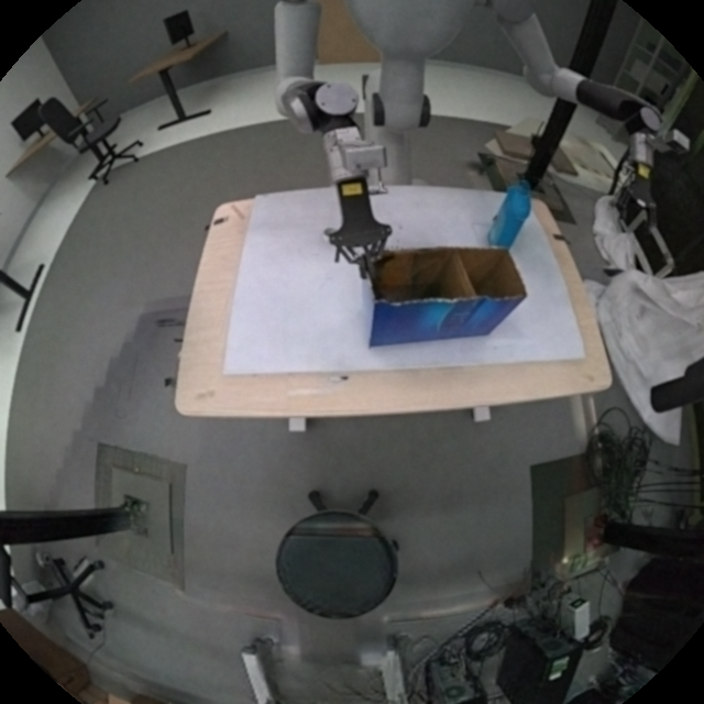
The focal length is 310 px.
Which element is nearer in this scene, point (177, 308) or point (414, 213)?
point (414, 213)

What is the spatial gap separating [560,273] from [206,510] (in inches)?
58.46

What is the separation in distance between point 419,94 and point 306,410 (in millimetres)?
798

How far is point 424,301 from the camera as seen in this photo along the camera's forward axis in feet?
1.357

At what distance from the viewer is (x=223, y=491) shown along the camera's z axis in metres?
1.088

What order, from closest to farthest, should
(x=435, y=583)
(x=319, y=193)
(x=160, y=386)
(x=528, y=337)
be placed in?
(x=528, y=337) → (x=319, y=193) → (x=435, y=583) → (x=160, y=386)

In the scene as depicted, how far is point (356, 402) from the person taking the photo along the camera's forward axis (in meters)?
0.551

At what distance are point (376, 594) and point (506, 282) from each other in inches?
30.10

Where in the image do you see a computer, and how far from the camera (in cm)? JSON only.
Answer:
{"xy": [518, 651], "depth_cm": 68.0}

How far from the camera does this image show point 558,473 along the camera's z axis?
1.047 metres

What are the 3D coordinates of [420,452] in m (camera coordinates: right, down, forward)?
(0.267, 0.391, 1.124)

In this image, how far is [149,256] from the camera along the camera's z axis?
60.46 inches

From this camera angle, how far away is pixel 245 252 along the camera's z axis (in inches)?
26.33

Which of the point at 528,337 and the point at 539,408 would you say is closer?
the point at 528,337

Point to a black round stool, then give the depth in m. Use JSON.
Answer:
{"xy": [364, 574], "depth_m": 0.613}

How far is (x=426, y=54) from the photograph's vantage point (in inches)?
17.08

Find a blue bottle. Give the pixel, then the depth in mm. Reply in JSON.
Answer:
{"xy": [519, 205], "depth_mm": 496}

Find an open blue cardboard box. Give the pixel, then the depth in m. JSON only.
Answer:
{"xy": [426, 296], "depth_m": 0.586}

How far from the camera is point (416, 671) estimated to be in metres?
0.770

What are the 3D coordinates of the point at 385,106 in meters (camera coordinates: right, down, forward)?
(0.086, -0.630, 0.604)

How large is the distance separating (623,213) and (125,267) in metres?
2.293
